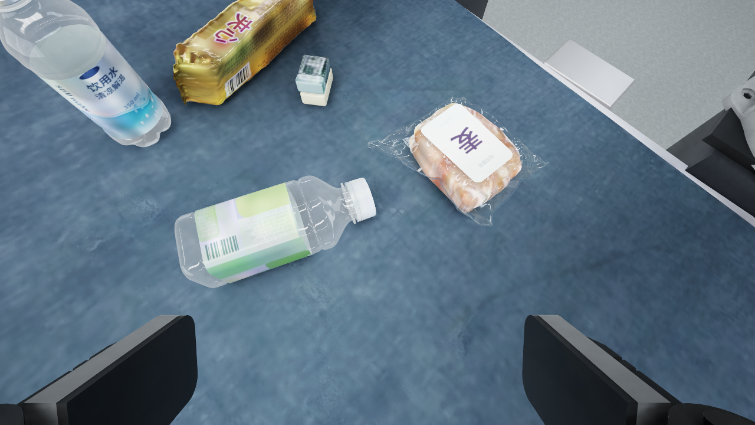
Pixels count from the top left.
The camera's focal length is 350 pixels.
For the jaws to reach the clear water bottle at [56, 46], they need to travel twenty-one centimetres to the left, thirteen centimetres up and sixteen centimetres forward.
The lateral correction needed for the bread at [482, 176] is to the right.
The off-center distance of the spot at pixel [166, 91] from the gripper centerline is twenty-two centimetres to the left.
The spot at pixel [372, 154] sits twenty-seven centimetres from the gripper's fingertips.
The along-axis distance from the fingertips to the bread at [482, 176] works out to twenty-one centimetres.
